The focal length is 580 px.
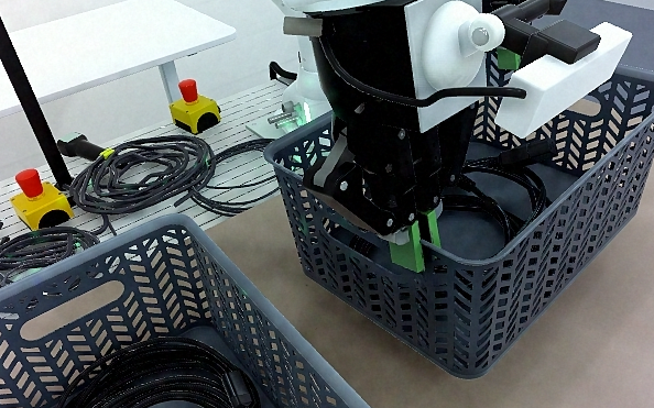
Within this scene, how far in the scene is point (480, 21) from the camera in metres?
0.246

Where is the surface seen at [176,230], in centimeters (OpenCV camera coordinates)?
(-13.0, 2.3, 49.8)

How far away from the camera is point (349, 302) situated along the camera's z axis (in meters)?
0.499

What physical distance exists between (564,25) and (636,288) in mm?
396

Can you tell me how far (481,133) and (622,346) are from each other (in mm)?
280

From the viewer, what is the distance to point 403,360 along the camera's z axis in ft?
1.667

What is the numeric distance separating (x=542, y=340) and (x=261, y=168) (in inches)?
26.18

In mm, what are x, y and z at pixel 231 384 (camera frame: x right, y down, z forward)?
(-72, 136, 433)

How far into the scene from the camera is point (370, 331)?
538 millimetres

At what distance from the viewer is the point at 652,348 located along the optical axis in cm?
49.1

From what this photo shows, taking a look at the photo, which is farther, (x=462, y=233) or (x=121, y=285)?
(x=121, y=285)

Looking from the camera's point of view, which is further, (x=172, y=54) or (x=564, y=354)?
(x=172, y=54)

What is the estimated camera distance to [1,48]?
3.012ft

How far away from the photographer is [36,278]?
1.476ft

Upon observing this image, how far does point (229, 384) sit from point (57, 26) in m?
1.643

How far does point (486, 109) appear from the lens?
2.135 ft
